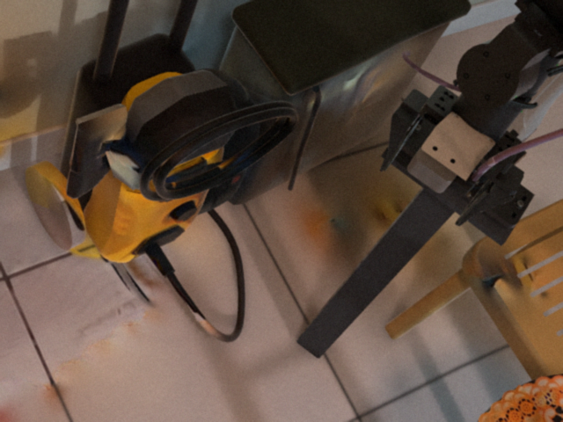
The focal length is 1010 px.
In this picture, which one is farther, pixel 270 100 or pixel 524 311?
pixel 270 100

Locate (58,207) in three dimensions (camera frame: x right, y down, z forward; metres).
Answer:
(-0.405, -0.007, 1.830)

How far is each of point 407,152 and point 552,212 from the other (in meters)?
0.496

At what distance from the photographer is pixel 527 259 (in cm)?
171.2

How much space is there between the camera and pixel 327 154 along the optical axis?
7.057ft

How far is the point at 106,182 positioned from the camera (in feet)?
5.584

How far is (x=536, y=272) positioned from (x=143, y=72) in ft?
2.416

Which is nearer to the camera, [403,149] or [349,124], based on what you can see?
[403,149]

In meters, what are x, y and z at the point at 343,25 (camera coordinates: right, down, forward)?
(0.109, -0.327, 1.779)

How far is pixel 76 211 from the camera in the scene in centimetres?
182.2

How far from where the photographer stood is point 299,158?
195.8 centimetres

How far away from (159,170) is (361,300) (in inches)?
18.56

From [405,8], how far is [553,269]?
0.540 metres

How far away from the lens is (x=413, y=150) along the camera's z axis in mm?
1387

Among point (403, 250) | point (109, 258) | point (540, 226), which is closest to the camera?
point (403, 250)

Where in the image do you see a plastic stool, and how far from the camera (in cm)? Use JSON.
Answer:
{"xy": [537, 350], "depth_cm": 163.3}

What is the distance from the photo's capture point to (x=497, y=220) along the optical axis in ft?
4.540

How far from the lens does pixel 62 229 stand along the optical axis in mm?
1865
